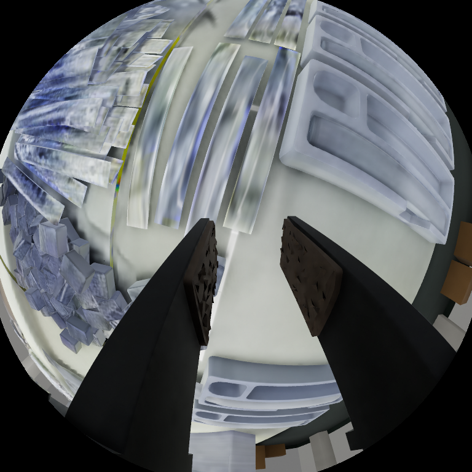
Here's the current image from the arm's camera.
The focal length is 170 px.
- the pale blue tray seen at column 345, row 104 horizontal side vs hand: Right.
- sideways move to the spot at pixel column 200, row 64: 3.7 cm left.
- L/R offset from the fingertips to the spot at pixel column 199, row 121: 3.2 cm left.
